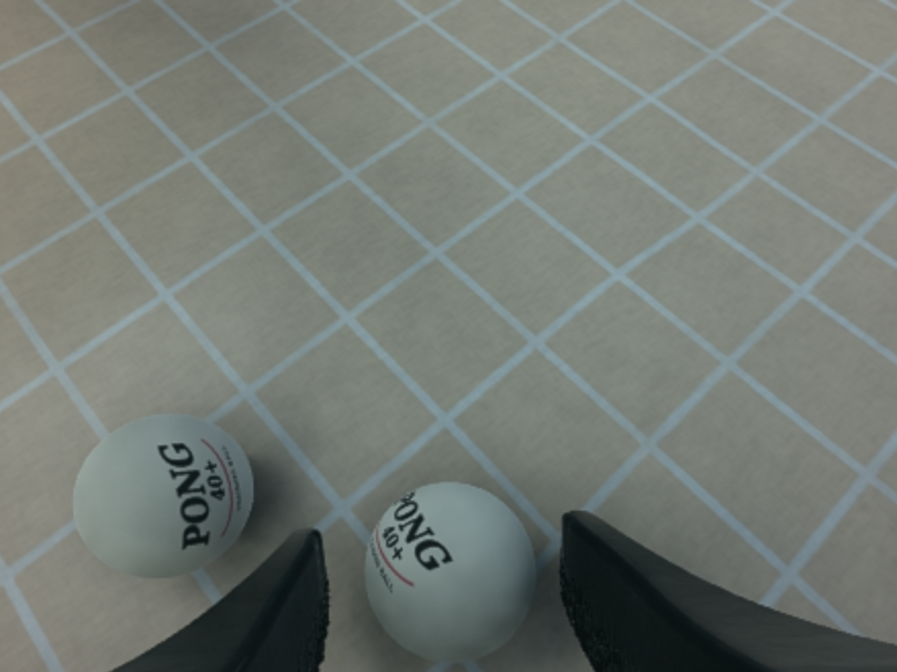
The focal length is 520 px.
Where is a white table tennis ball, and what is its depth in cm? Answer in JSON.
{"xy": [475, 544], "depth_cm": 10.7}
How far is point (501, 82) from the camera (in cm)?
21.5
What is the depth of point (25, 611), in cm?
13.9
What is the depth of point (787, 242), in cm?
18.4
